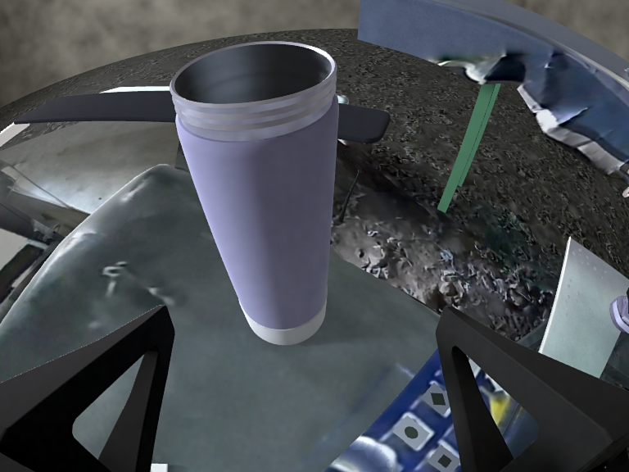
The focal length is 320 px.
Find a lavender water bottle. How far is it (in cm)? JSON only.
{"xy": [229, 117], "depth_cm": 9.3}
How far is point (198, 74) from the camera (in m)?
0.12
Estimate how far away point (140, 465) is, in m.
0.07
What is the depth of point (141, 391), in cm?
8.6
